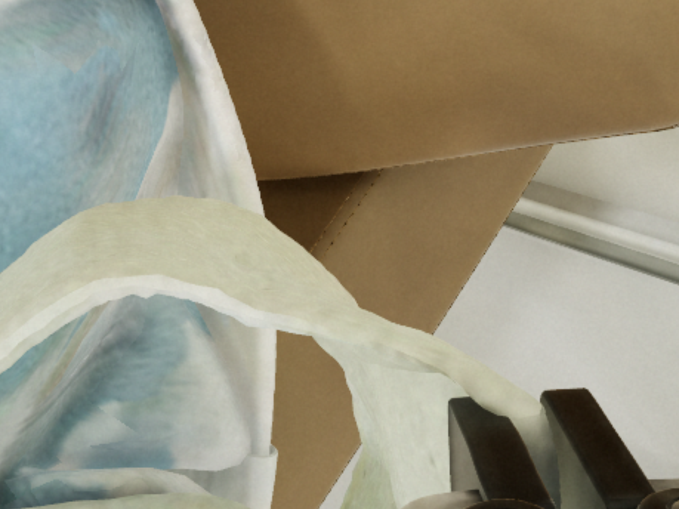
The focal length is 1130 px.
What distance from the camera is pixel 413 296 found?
0.549m

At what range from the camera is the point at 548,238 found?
935 mm

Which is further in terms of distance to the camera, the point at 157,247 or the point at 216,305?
the point at 157,247

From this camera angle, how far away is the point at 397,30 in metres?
0.397

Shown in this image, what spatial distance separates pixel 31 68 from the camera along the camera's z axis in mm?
281

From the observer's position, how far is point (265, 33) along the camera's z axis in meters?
0.414

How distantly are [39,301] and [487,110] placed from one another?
299mm

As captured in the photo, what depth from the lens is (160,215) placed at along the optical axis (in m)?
0.234

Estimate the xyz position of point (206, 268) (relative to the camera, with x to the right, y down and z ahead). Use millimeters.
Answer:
(-20, 2, 170)

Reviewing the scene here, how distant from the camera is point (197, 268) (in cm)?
16.9

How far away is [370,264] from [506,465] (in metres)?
0.383

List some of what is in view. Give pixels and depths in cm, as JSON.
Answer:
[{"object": "white fabric basket", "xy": [231, 170], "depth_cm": 35.7}, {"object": "pale green towel", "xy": [311, 302], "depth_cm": 17.4}]

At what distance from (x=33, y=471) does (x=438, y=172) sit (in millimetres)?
269

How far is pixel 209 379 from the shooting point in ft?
1.228

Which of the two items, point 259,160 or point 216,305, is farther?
point 259,160

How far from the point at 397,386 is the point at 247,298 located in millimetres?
55

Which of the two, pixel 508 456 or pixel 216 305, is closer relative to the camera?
pixel 508 456

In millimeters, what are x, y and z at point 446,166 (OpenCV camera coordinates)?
(51, -42, 540)
